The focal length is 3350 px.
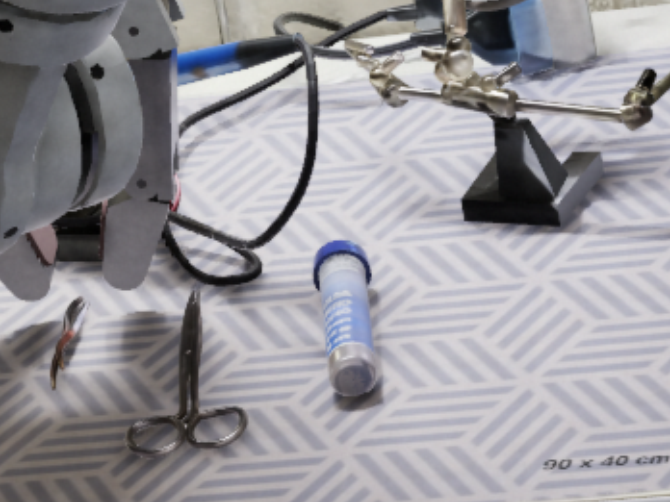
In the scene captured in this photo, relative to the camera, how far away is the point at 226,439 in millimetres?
1506

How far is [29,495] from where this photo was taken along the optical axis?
1499mm

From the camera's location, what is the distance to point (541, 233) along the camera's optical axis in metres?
1.636

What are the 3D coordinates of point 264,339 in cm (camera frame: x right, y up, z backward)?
(-3.3, -4.2, -158.9)

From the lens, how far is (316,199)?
5.602ft

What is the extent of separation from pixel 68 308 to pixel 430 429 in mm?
228

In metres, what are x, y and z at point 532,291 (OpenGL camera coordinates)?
(0.093, -0.019, -1.587)

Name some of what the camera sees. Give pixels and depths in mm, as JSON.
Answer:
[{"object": "blue solder wire tube", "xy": [347, 335], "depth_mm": 1534}, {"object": "steel scissors", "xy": [185, 358], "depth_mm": 1576}, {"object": "black cord", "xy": [312, 102], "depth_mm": 1560}]

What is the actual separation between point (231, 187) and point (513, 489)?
35.0 cm

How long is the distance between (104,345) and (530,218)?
0.218 metres

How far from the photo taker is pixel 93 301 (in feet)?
5.415

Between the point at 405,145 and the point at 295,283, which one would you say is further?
the point at 405,145

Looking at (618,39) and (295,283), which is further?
(618,39)

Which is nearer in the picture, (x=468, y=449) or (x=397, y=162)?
(x=468, y=449)

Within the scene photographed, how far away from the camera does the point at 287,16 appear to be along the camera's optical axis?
6.018 ft

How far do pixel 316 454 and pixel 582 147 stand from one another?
0.295 m

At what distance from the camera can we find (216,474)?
1489 millimetres

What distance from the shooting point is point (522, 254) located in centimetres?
162.0
